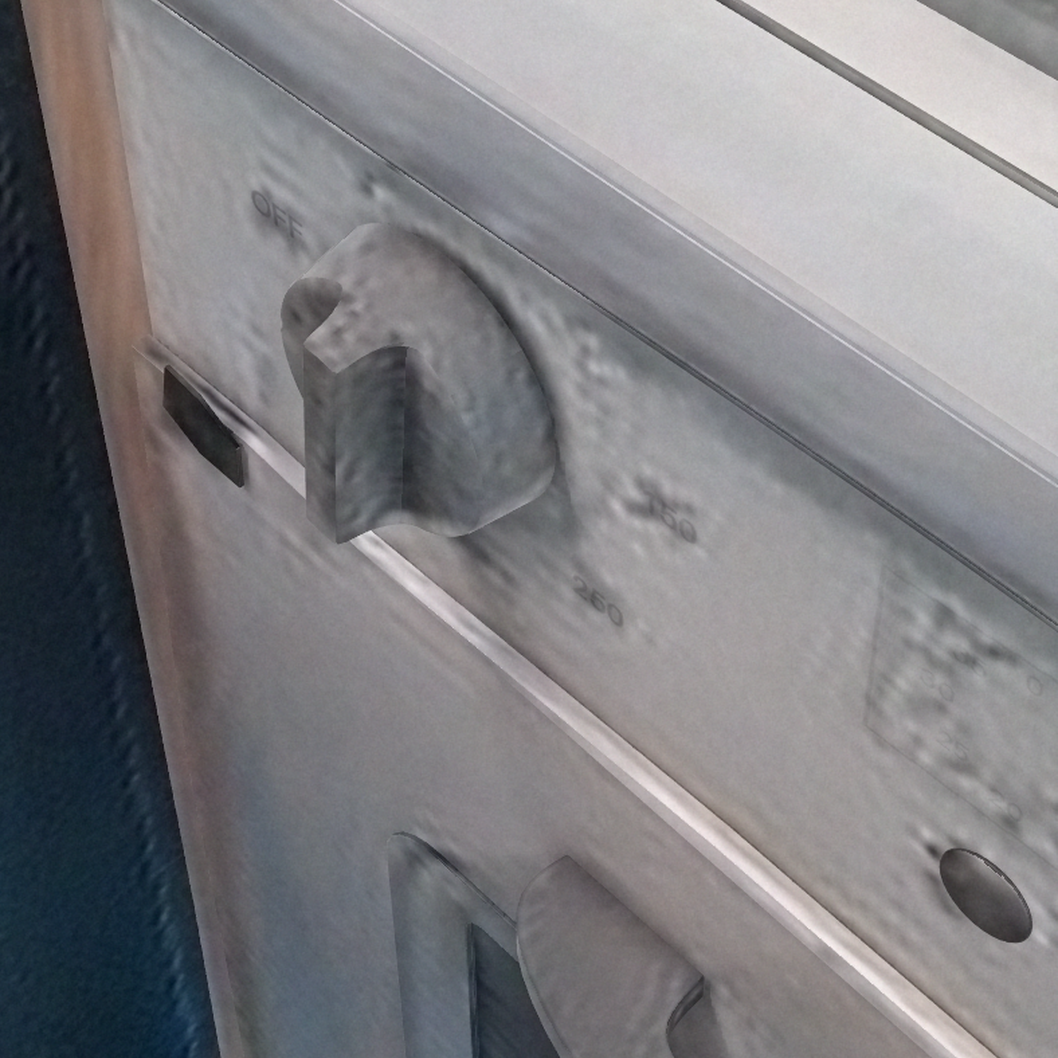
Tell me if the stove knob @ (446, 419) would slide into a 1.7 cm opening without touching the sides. Nope
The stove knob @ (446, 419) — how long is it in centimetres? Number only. 4.3
